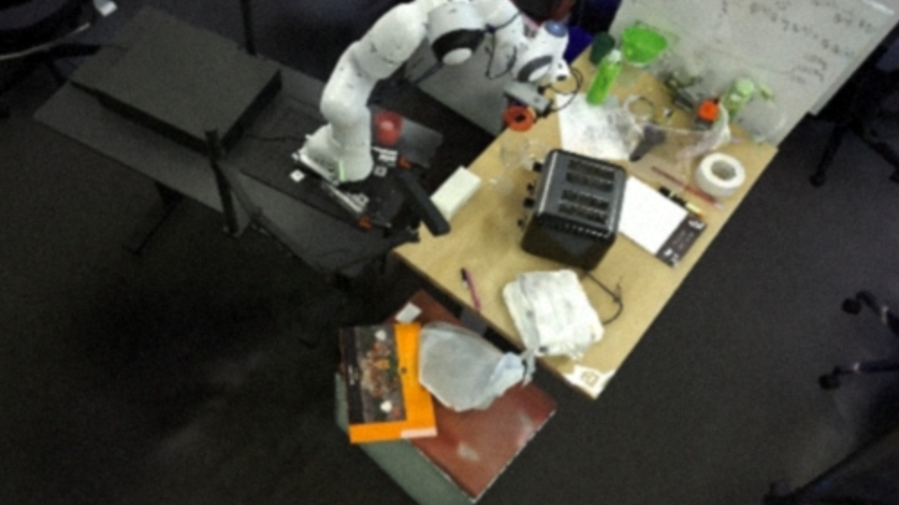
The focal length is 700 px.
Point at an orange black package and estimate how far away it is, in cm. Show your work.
Location: (387, 358)
Edge pixels: (382, 325), (393, 440)
Size in the image = √((393 − 382)² + (440 − 325)²) = 116 px
Physical size ≈ 35.5 cm
Depth = focal length × physical size ÷ size in the image = 700 × 35.5 ÷ 116 = 214.2 cm
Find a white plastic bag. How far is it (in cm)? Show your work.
Location: (569, 333)
Edge pixels: (548, 271), (573, 352)
Size in the image = √((573 − 548)² + (352 − 271)²) = 85 px
Physical size ≈ 24.2 cm
Depth = focal length × physical size ÷ size in the image = 700 × 24.2 ÷ 85 = 199.3 cm
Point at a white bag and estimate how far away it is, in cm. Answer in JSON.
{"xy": [461, 372], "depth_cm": 200.7}
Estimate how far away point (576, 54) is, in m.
2.909
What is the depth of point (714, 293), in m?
2.933
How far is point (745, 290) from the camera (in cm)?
294.7
